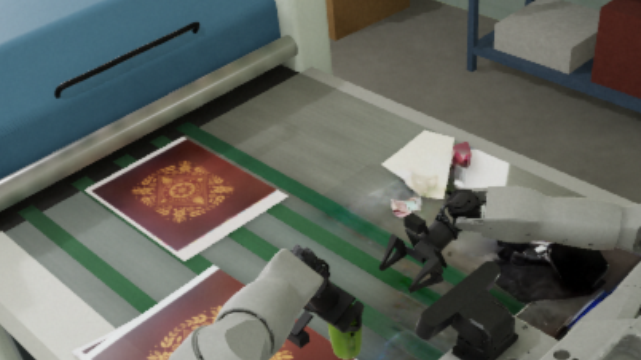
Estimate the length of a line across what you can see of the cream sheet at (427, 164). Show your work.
Actual span ~ 19.1 cm
Edges: (390, 157), (449, 168)
Apparent span = sqrt((449 - 390)**2 + (168 - 157)**2) = 60 px
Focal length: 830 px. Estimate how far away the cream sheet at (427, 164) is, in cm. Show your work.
Depth = focal length * actual span / apparent span = 830 * 19.1 / 60 = 264.2 cm
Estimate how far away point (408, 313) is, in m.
2.055
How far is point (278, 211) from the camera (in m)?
2.411
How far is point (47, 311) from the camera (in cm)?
217.1
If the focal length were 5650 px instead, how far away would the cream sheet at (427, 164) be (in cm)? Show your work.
Depth = focal length * actual span / apparent span = 5650 * 19.1 / 60 = 1798.6 cm
